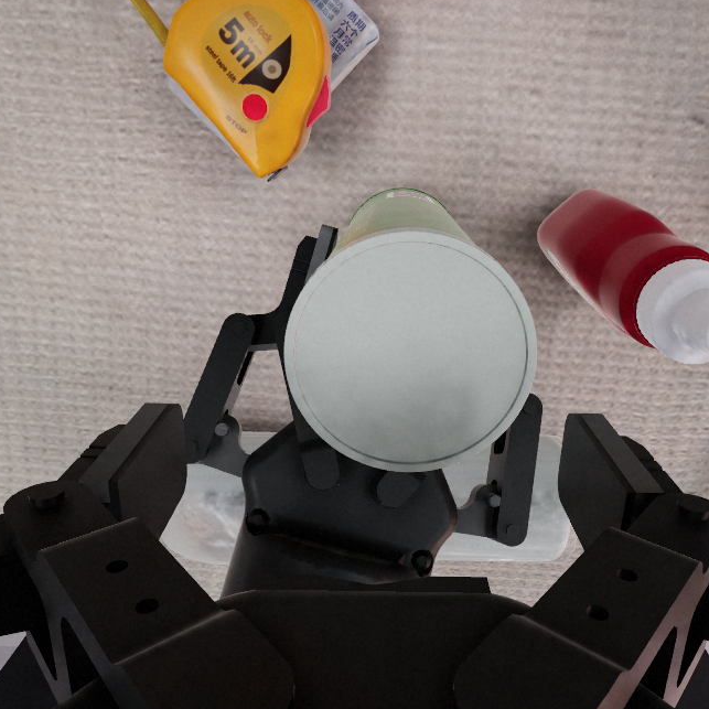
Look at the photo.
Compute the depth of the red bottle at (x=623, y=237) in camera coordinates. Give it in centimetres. The red bottle at (x=623, y=237) sits about 27.6 cm away.
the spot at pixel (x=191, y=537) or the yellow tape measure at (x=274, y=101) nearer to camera The yellow tape measure at (x=274, y=101) is the nearer one.
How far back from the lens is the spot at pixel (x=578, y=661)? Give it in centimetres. Estimated at 6.2 cm.
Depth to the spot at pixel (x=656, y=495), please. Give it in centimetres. It's roughly 10.8 cm from the lens.
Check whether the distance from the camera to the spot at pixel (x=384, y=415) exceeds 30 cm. no
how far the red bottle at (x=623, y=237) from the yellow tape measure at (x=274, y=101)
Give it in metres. They're about 0.161 m apart.
